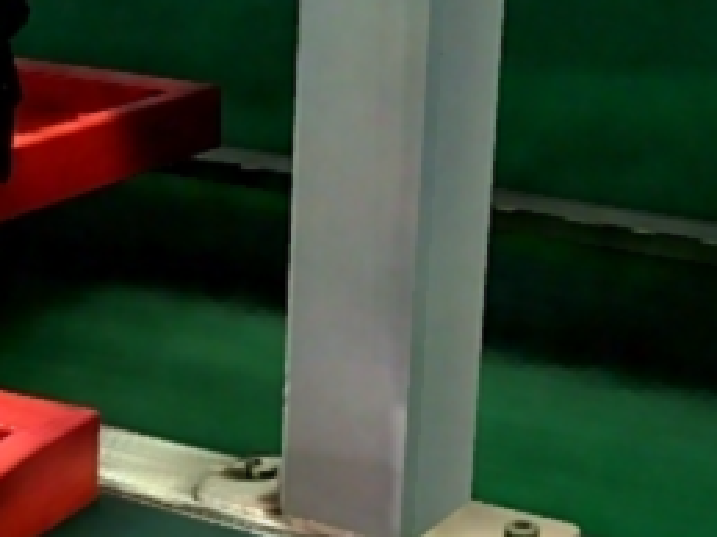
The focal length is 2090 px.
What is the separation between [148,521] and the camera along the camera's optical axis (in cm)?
65.1

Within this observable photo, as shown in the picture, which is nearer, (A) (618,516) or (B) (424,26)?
(B) (424,26)

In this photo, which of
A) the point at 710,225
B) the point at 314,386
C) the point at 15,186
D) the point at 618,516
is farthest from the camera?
the point at 710,225

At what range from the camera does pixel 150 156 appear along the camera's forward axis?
2.948ft

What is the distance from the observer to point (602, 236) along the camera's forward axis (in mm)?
996

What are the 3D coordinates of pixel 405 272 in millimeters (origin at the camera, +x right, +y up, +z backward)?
(14, -1, -604)

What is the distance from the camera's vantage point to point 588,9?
1647mm

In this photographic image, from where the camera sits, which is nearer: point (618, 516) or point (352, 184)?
point (352, 184)

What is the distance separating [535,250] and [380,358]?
1.249 feet

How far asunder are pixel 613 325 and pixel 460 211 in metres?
0.277

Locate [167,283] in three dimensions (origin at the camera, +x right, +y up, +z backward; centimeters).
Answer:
(-8.4, -0.7, -91.4)

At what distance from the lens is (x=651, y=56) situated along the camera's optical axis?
145.7 centimetres

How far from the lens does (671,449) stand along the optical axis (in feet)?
2.430

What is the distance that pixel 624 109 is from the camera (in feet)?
4.204

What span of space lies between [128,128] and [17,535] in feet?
0.958

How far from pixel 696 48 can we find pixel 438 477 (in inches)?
35.93

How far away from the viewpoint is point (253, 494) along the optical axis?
2.165 ft
